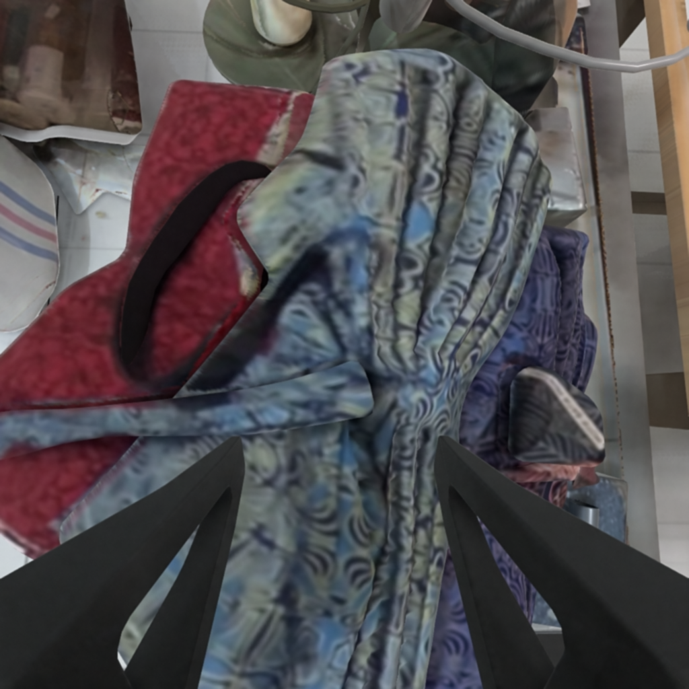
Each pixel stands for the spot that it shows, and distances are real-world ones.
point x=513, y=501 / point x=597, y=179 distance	20.2 inches
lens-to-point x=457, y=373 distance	6.0 inches
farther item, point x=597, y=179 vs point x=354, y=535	Point x=597, y=179
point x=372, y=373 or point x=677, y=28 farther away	Point x=677, y=28
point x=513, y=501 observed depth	2.8 inches
